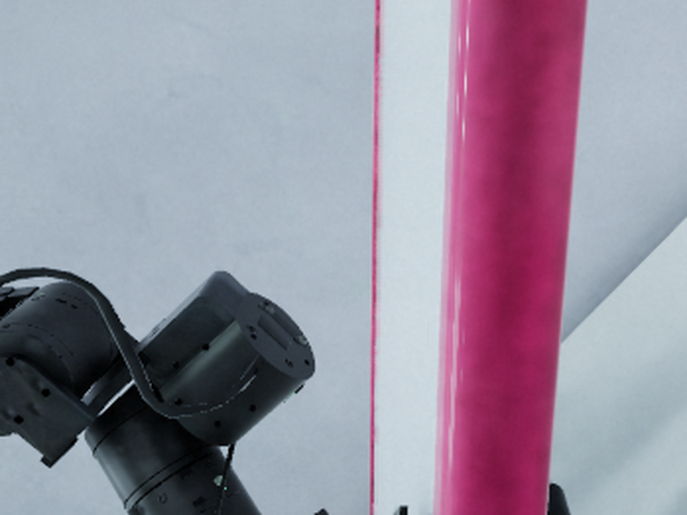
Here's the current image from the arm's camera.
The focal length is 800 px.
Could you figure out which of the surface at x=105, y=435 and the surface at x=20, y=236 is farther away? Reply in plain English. My answer is the surface at x=20, y=236.
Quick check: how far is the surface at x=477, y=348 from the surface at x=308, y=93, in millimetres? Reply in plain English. Roughly 538 mm in a straight line.
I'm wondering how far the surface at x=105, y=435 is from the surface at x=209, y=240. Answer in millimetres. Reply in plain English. It's about 219 mm.
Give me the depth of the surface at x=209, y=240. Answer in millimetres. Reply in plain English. I'd estimate 599 mm.
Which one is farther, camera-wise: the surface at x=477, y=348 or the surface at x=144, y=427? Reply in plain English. The more distant is the surface at x=144, y=427.
